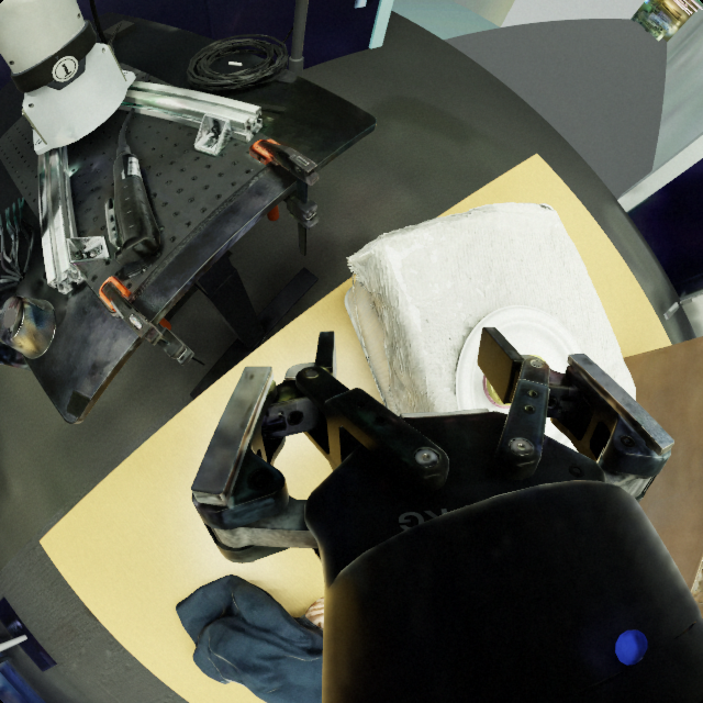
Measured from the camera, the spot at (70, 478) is 963 millimetres away.
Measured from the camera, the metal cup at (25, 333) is 269 millimetres away.
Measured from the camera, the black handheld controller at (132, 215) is 308 millimetres away.
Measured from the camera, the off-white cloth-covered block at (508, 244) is 351 millimetres away.
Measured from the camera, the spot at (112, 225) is 307 millimetres away.
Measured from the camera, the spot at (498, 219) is 351 millimetres away.
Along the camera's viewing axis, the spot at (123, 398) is 1065 millimetres out.
